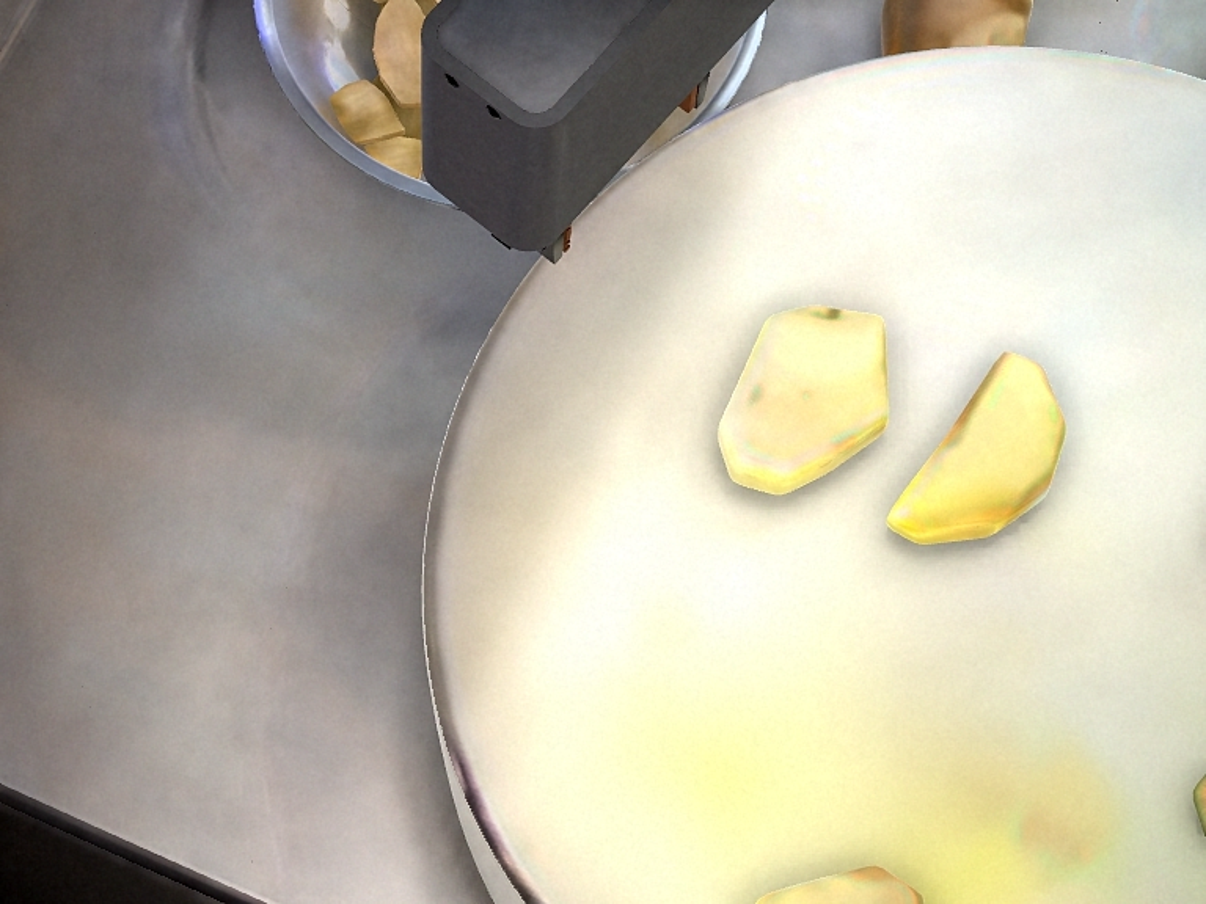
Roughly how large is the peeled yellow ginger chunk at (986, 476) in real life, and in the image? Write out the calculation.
True span: about 6.3 cm
Endpoints: (940, 542), (1050, 386)
Apparent span = sqrt((1050 - 940)^2 + (542 - 386)^2) = 191 px
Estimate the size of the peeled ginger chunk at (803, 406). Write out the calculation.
True span: about 5.9 cm
Endpoints: (803, 306), (803, 484)
Apparent span = 484 - 306 = 178 px
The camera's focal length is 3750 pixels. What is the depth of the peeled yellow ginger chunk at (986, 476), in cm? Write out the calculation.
Distance = focal length * true span / apparent span = 3750 * 6.3 / 191 = 123.7 cm
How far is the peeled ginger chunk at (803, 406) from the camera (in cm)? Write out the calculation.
Distance = focal length * true span / apparent span = 3750 * 5.9 / 178 = 124.3 cm
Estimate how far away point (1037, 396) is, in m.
1.190
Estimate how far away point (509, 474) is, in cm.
119.9
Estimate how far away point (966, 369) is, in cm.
121.0
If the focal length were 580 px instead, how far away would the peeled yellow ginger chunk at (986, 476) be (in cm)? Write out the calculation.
Distance = focal length * true span / apparent span = 580 * 6.3 / 191 = 19.1 cm
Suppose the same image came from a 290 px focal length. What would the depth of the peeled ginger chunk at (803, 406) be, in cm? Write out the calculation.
Distance = focal length * true span / apparent span = 290 * 5.9 / 178 = 9.6 cm
